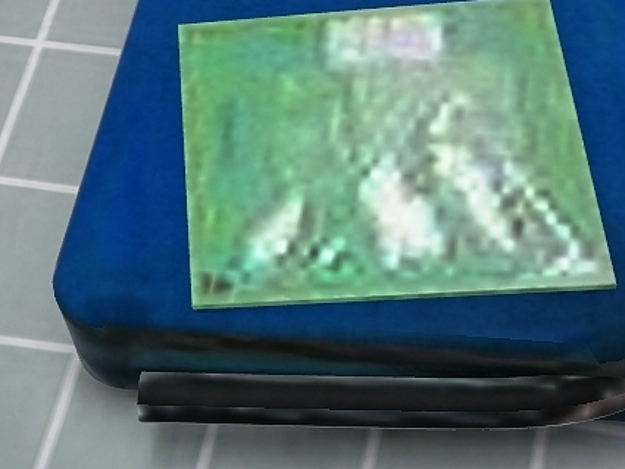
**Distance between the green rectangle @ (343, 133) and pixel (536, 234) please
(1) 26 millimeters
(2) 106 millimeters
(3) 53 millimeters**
(3) 53 millimeters

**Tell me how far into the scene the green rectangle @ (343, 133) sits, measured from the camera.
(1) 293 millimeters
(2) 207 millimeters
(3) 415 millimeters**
(3) 415 millimeters

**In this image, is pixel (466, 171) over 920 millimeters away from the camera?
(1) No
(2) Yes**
(1) No

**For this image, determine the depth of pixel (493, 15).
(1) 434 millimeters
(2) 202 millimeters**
(1) 434 millimeters

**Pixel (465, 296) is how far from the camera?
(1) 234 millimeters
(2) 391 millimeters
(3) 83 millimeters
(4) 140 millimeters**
(2) 391 millimeters

